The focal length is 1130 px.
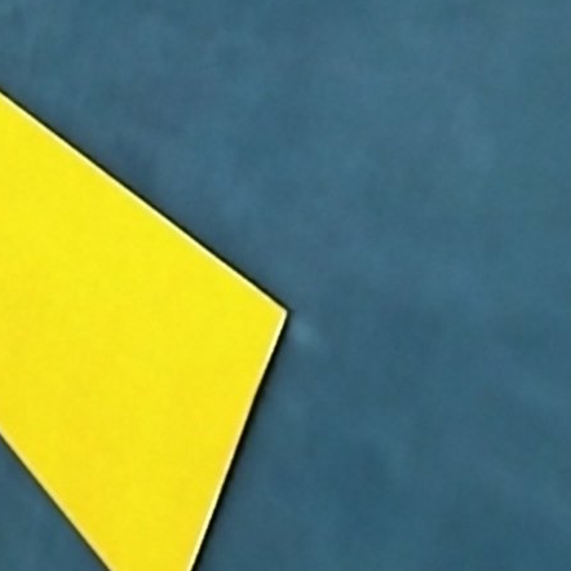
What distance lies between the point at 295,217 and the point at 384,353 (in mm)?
21

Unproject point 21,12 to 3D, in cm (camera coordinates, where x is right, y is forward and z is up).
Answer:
(-4.4, 18.4, 4.6)

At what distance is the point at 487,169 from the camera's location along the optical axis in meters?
0.119

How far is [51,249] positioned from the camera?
0.557 feet

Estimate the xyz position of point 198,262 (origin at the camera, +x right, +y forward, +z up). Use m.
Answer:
(-0.011, 0.147, 0.003)

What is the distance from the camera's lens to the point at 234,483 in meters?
0.142

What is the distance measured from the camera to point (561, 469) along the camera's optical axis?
111mm

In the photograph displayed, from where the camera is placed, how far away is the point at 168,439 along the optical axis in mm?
148

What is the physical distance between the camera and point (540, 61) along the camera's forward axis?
0.115 meters

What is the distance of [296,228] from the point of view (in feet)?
0.451

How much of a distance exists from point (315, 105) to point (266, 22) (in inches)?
0.59

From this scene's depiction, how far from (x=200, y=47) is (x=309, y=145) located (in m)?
0.026

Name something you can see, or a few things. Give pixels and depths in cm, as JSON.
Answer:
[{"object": "yellow card", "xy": [96, 377], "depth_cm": 16.0}]

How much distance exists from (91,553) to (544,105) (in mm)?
90

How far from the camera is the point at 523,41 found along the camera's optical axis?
117 millimetres
